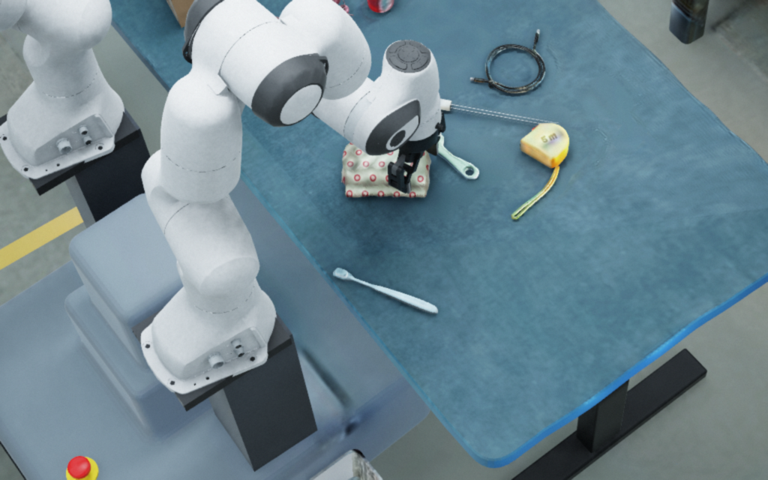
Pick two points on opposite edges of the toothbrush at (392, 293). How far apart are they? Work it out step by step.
Physical size ≈ 18.7 cm
Edge pixels: (333, 271), (437, 311)
Size in pixels = √((437 - 333)² + (311 - 271)²) = 111 px
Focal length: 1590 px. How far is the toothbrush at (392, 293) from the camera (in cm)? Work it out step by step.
Depth = focal length · physical size / size in pixels = 1590 · 18.7 / 111 = 267.9 cm
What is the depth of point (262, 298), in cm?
254.8
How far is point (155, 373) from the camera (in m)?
2.562
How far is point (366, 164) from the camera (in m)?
2.717
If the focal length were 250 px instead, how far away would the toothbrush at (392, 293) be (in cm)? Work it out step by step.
Depth = focal length · physical size / size in pixels = 250 · 18.7 / 111 = 42.1 cm
